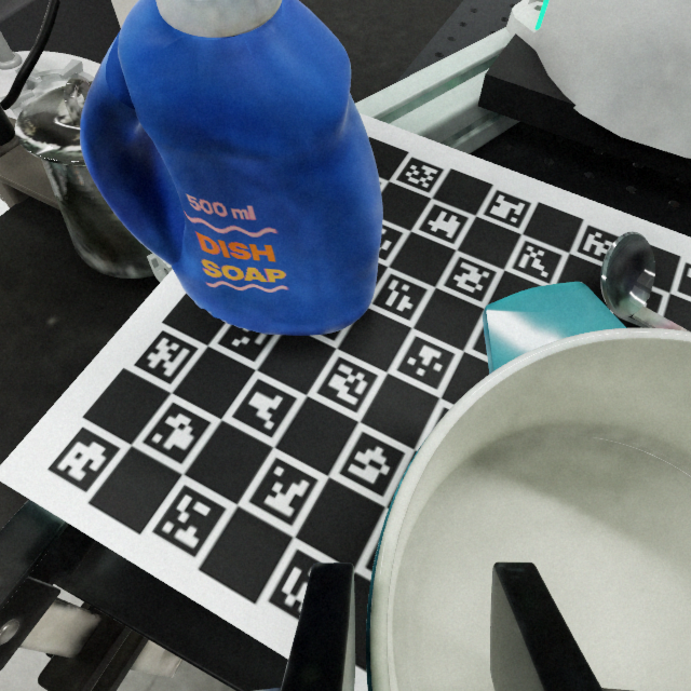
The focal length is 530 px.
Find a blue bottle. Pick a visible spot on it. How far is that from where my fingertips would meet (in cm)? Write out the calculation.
Where the fingertips would meet: at (425, 612), depth ≈ 9.3 cm
Blue bottle: at (194, 123), depth ≈ 10.8 cm
Forward = object depth − fingertip depth = 10.8 − 9.3 = 1.5 cm
Right of the fingertips ≈ -4.6 cm
Down from the fingertips ≈ -9.2 cm
Straight-line distance = √(forward² + right² + down²) = √(1.5² + (-4.6)² + (-9.2)²) = 10.4 cm
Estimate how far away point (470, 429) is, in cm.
13.0
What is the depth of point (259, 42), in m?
0.100
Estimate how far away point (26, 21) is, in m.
0.960
